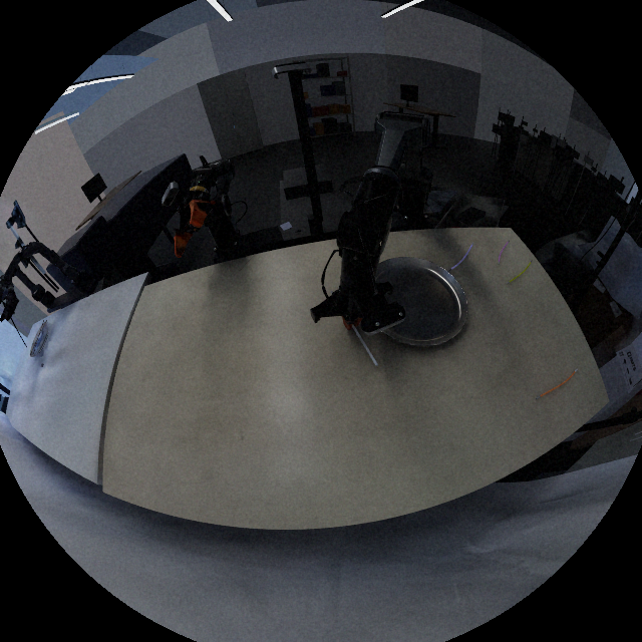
Out of the spot at (320, 424) and the spot at (262, 354), which one is the farther away? That would be the spot at (262, 354).
From where the camera stands, is the spot at (527, 253) or the spot at (332, 421) closer? It looks like the spot at (332, 421) is nearer.
What distance separates the spot at (393, 297) from the camera? I'd say 53.3 cm.
Find the depth of the spot at (539, 375). Close to 37.0 cm.
Calculate the distance from the spot at (539, 375) to the spot at (527, 253). It comes to 46.3 cm.
Is the spot at (187, 365) less than 20 cm out from the lens? (yes/no) no
I'd like to know the distance between the spot at (332, 421) and the spot at (187, 365). Best guess: 36.4 cm.
